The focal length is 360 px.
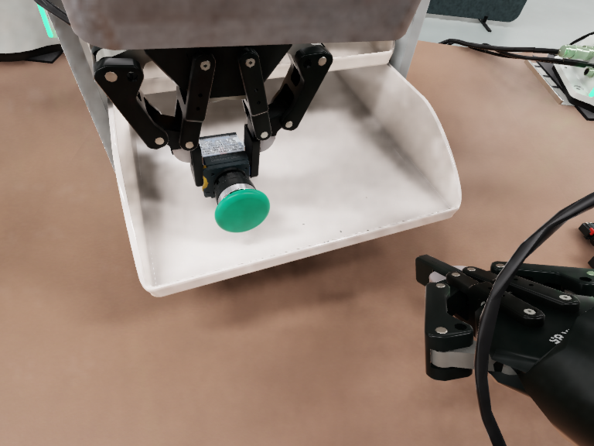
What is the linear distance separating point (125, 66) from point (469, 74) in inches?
27.09

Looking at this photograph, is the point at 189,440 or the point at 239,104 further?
the point at 239,104

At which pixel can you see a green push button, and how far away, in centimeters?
[232, 193], 23.8 centimeters

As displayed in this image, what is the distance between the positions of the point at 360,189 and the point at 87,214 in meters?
0.293

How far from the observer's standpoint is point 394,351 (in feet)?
1.039

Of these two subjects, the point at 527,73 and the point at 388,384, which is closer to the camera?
the point at 388,384

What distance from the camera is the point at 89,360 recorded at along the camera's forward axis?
293 mm

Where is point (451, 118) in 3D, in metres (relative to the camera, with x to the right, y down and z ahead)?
(0.248, -0.169, 0.580)

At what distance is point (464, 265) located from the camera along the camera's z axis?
0.388 m

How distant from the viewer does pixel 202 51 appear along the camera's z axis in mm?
193

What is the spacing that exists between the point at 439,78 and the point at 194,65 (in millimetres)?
597

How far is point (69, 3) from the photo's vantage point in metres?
0.100

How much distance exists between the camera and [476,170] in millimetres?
499

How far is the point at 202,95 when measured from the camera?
0.684 ft

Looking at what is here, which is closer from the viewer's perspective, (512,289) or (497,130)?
(512,289)

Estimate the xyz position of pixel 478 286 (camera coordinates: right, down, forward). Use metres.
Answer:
(0.105, 0.037, 0.210)

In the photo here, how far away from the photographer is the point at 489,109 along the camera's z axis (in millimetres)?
613

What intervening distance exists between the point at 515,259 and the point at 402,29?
4.09 inches
